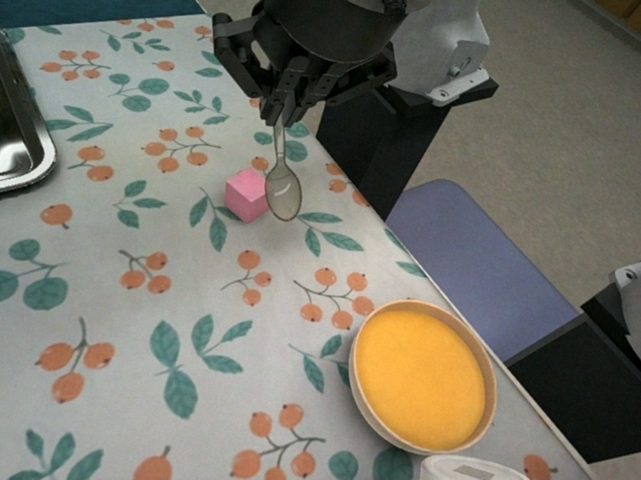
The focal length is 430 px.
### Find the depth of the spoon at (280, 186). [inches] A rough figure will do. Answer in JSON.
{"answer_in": 14}

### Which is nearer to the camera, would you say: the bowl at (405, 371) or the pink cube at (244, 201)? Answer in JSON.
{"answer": "bowl"}

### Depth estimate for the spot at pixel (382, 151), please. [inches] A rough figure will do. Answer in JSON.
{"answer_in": 27}

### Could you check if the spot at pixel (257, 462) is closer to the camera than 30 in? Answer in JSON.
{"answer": true}

